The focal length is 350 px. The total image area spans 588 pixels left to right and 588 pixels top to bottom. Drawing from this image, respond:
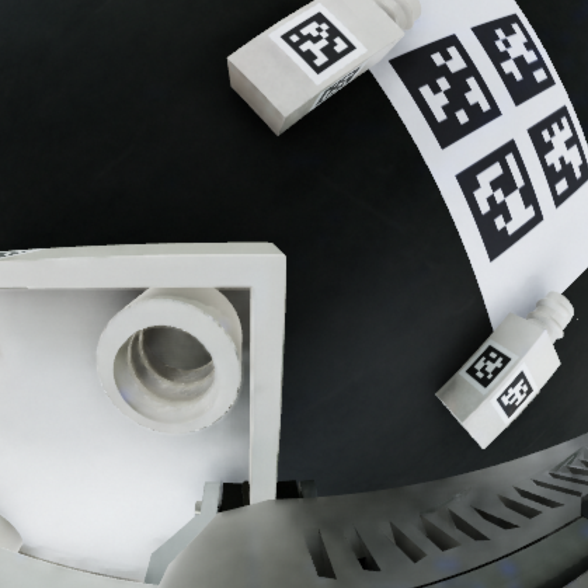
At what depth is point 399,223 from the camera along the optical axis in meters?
0.149

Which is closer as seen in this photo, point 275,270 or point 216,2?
point 275,270

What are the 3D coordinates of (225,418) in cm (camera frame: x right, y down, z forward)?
(-2.0, 3.8, 9.9)

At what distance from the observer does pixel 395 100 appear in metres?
0.136

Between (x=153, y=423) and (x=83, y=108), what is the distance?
0.136m

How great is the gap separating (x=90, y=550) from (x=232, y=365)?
0.435 ft

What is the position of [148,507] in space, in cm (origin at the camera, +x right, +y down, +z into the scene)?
(-5.1, 8.0, 10.4)

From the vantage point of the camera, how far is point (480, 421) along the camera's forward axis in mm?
146

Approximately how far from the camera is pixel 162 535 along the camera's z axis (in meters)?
0.108

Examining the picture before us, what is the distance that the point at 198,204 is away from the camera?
0.447 feet

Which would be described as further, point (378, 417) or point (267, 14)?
point (378, 417)

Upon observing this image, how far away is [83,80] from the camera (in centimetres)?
11.5

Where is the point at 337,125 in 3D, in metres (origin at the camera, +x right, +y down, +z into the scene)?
(0.020, -0.071, 0.136)

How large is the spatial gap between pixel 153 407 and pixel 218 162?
10.1cm

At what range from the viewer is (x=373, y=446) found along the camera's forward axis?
0.177 metres

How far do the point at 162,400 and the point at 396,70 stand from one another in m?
0.160

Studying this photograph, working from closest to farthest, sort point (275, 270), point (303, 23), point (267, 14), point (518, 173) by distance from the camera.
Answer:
1. point (275, 270)
2. point (303, 23)
3. point (267, 14)
4. point (518, 173)

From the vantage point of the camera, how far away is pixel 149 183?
5.16 inches

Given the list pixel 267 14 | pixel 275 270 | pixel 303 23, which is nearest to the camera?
pixel 275 270

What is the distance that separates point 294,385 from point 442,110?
149 millimetres

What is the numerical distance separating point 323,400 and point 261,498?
8.8cm

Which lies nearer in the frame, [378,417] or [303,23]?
[303,23]

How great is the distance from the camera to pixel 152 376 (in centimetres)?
8.3
